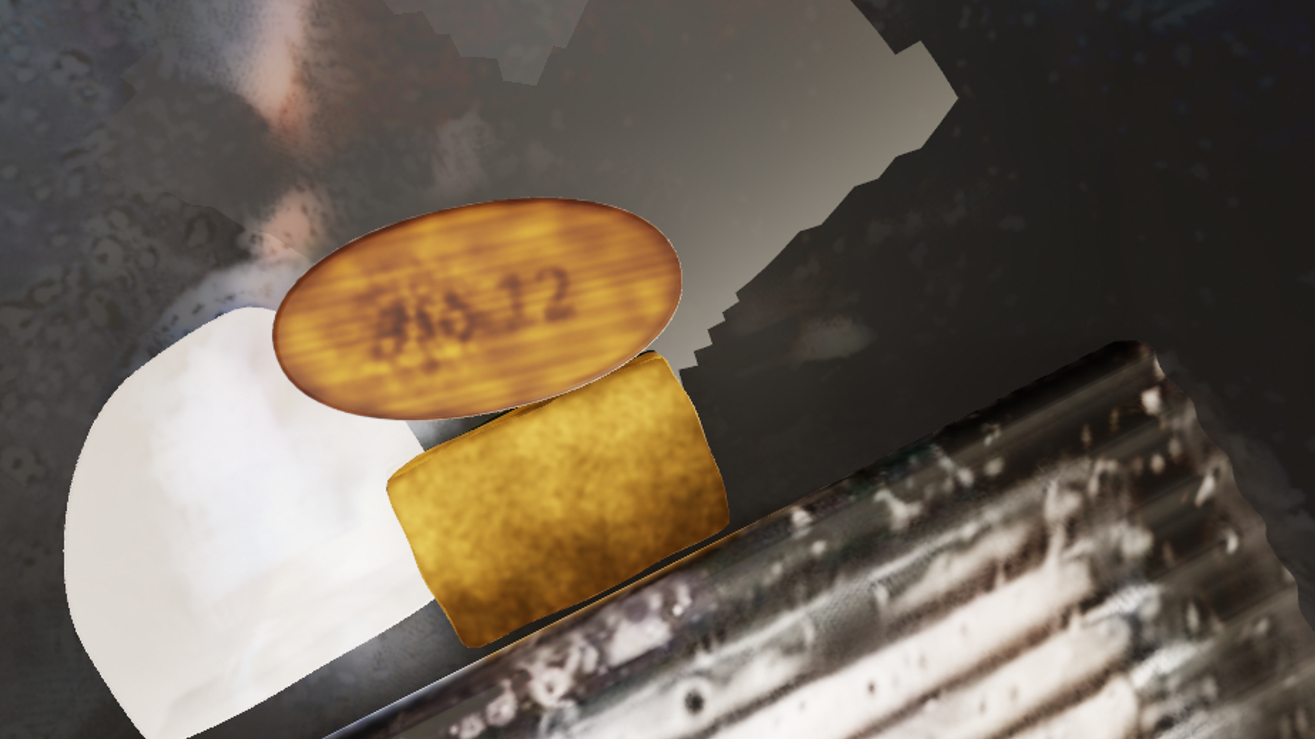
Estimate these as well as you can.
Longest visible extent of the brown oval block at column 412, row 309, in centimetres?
13.2

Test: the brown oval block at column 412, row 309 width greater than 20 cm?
no

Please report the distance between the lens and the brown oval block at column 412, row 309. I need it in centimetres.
30.9

